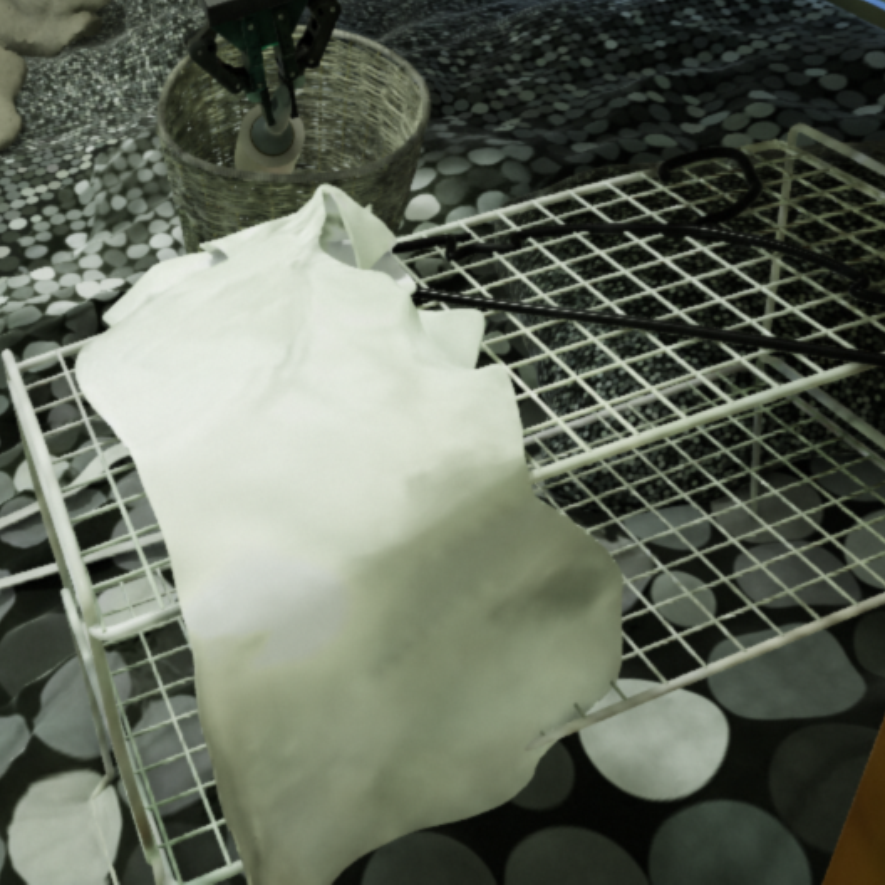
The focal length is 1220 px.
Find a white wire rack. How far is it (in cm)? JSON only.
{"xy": [813, 629], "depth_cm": 72.8}
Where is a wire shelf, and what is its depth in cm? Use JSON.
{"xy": [84, 585], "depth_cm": 53.5}
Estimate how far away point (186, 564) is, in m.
0.53
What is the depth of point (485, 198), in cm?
145.6
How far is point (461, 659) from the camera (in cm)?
62.6
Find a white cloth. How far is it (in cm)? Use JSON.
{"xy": [362, 585], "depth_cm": 54.9}
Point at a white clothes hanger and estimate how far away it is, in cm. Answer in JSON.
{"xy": [51, 570], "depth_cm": 104.2}
